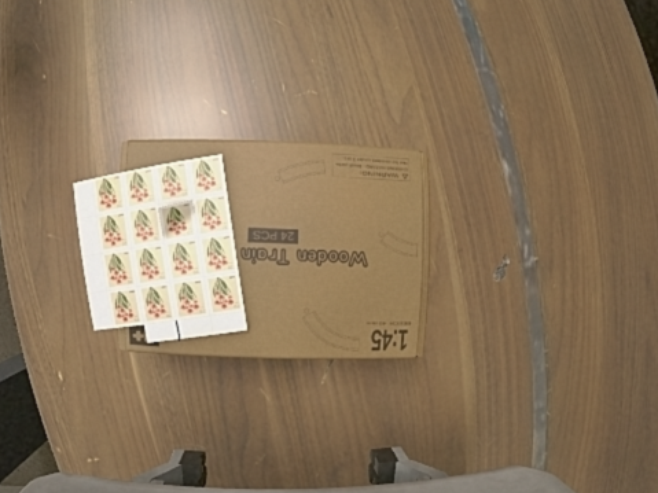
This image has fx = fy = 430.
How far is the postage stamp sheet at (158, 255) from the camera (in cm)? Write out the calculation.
Real size ≈ 11.2 cm
Edges: (146, 167), (171, 340)
Apparent size = √((171 − 146)² + (340 − 167)²) = 175 px
Depth = focal length × real size ÷ apparent size = 430 × 11.2 ÷ 175 = 27.5 cm
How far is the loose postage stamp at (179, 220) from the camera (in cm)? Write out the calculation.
Real size ≈ 2.2 cm
Edges: (160, 224), (195, 218)
Apparent size = √((195 − 160)² + (224 − 218)²) = 36 px
Depth = focal length × real size ÷ apparent size = 430 × 2.2 ÷ 36 = 26.3 cm
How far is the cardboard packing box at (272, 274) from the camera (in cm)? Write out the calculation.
Real size ≈ 14.0 cm
Edges: (271, 358), (276, 141)
Apparent size = √((276 − 271)² + (358 − 141)²) = 217 px
Depth = focal length × real size ÷ apparent size = 430 × 14.0 ÷ 217 = 27.7 cm
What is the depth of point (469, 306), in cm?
34.3
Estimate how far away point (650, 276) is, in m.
0.344
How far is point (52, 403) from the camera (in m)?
0.344
